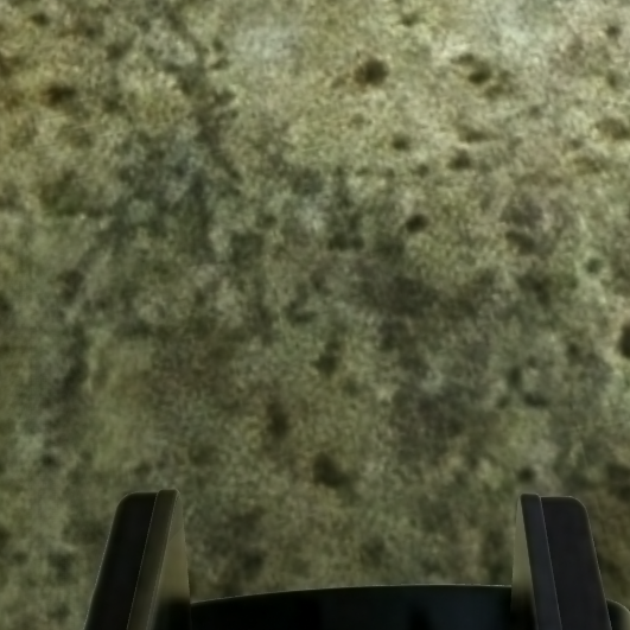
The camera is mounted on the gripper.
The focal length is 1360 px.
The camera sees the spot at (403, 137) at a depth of 28.8 centimetres.
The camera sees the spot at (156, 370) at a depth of 27.3 centimetres.
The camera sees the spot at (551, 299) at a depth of 27.4 centimetres.
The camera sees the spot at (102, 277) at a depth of 28.0 centimetres.
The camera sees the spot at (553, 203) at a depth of 28.1 centimetres.
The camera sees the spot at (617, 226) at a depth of 27.9 centimetres.
